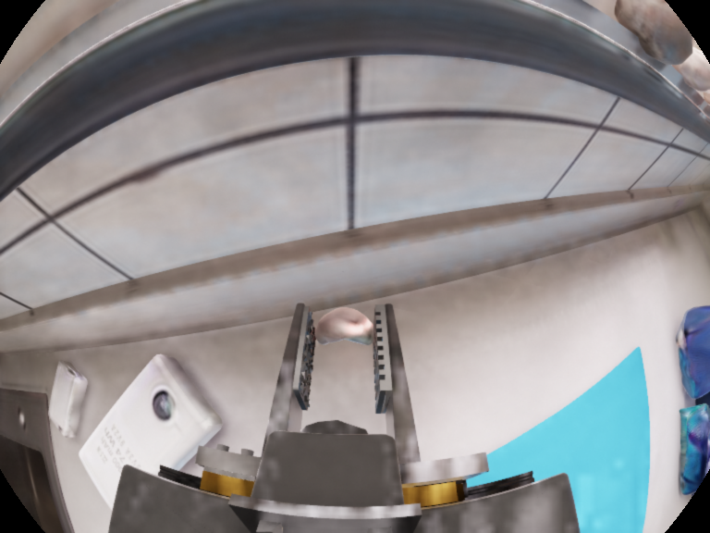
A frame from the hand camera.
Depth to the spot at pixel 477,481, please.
Around 14.7 centimetres

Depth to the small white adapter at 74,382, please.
Around 14.9 centimetres

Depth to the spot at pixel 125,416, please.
Around 13.6 centimetres

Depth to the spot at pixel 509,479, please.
Around 7.2 centimetres

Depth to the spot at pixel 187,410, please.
Around 14.4 centimetres

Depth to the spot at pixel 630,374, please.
Around 16.9 centimetres

